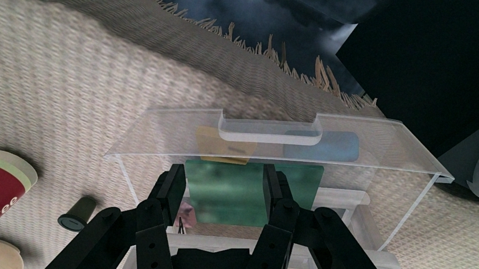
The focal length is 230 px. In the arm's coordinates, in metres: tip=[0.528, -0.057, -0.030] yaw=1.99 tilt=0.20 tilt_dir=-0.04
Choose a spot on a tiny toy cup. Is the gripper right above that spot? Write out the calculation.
Tiny toy cup: at (77, 221)
Where the gripper would land: (227, 155)
Gap right in the picture ≈ -0.164 m
Gap up in the picture ≈ -0.099 m
Picture right, in the arm's axes = (cos(yaw), sin(yaw)) = (cos(1.99), sin(1.99)) = (-0.407, 0.913)
Picture up, in the arm's axes = (-sin(yaw), cos(yaw)) = (-0.913, -0.407)
Move = gap right × picture right + gap up × picture up = -0.164 × (-0.407, 0.913) + (-0.099) × (-0.913, -0.407) = (0.157, -0.109) m
Goal = tip + move = (0.528, -0.057) + (0.157, -0.109) = (0.685, -0.166) m
Length of the move = √(0.157² + (-0.109)²) = 0.191 m
Lined up (within 0.02 m)? 0.191 ≥ 0.02, so no
